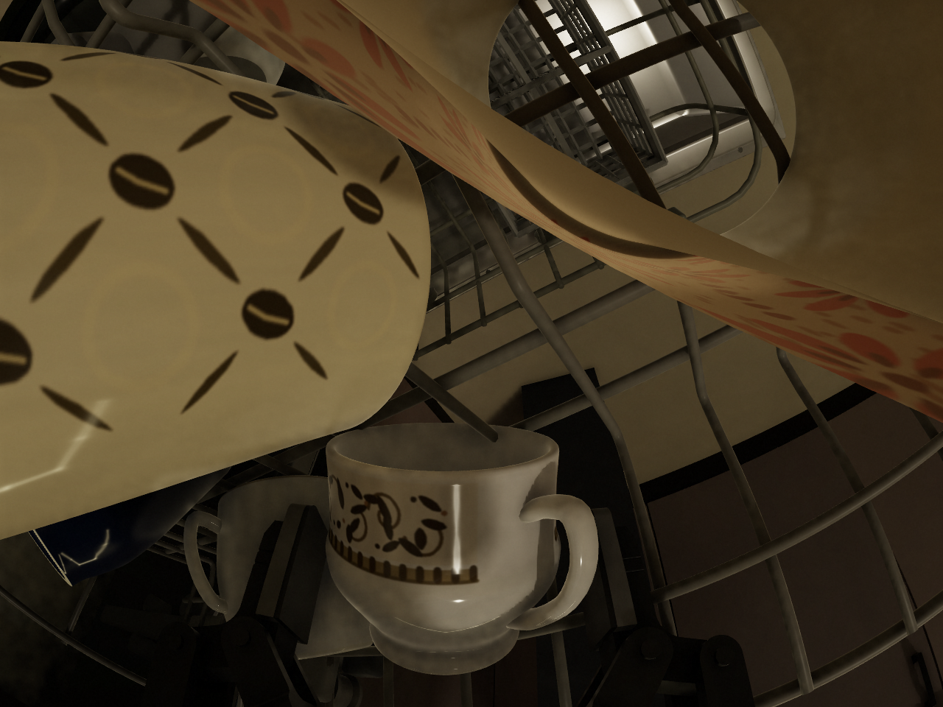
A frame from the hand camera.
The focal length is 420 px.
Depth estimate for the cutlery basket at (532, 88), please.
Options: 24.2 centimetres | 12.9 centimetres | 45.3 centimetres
24.2 centimetres
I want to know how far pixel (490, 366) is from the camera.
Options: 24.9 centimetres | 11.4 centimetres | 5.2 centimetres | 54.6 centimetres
11.4 centimetres
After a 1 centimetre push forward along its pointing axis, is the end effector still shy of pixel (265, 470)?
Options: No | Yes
Yes
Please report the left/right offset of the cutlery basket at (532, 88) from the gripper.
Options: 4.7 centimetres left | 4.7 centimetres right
4.7 centimetres right
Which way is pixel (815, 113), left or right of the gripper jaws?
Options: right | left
right
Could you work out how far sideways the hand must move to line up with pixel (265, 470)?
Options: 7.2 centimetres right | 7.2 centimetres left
7.2 centimetres left
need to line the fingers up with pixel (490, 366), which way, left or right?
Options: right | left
right
